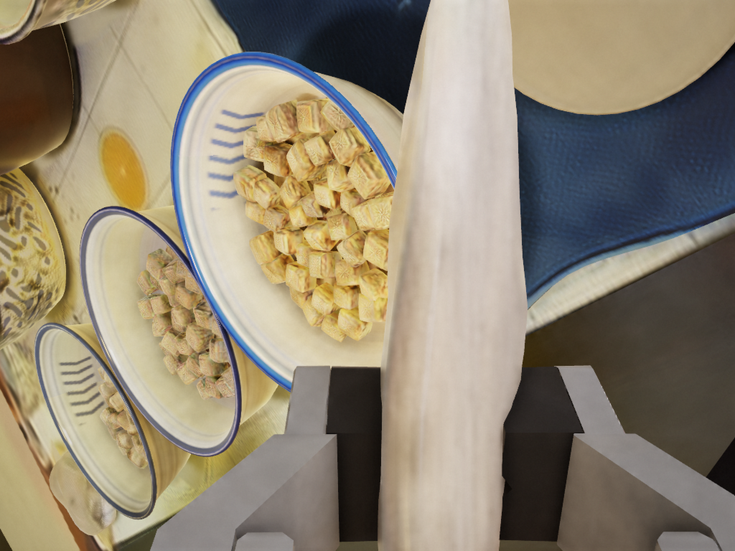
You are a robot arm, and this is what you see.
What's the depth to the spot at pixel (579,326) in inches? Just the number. 52.4
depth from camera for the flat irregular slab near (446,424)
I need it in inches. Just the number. 3.2
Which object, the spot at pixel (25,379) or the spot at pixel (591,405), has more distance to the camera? spot at pixel (25,379)
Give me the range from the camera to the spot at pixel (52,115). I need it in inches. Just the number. 25.3
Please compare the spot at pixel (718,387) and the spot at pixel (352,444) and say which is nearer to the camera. spot at pixel (352,444)
